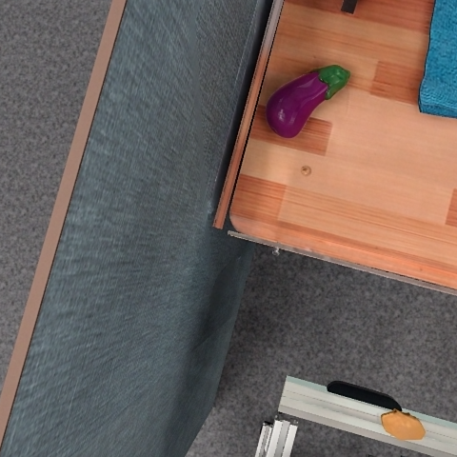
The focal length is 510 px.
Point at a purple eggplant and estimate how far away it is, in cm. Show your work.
Pixel: (298, 107)
Edges: (271, 128), (333, 64)
Size in pixels = sqrt((333 - 271)^2 + (128 - 64)^2) = 89 px
True size ≈ 7.2 cm
Distance from the camera = focal length * true size / size in pixels = 510 * 7.2 / 89 = 41.3 cm
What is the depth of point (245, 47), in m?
0.429
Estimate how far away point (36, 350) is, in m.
0.195
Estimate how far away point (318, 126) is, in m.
0.428
